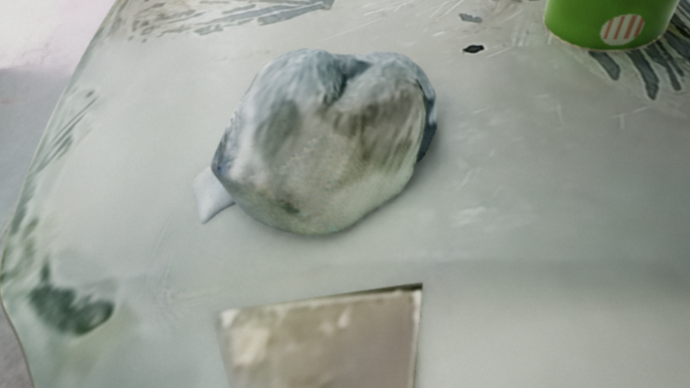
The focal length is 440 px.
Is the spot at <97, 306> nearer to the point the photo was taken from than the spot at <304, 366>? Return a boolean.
false
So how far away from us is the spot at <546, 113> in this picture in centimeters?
roughly 34.1 cm
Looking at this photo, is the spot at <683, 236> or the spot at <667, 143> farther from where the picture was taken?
the spot at <667, 143>
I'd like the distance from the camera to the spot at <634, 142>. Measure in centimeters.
roughly 31.3 cm
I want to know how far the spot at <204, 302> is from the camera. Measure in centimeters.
roughly 30.5 cm
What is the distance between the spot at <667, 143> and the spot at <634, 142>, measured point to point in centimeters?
roughly 2.0 cm
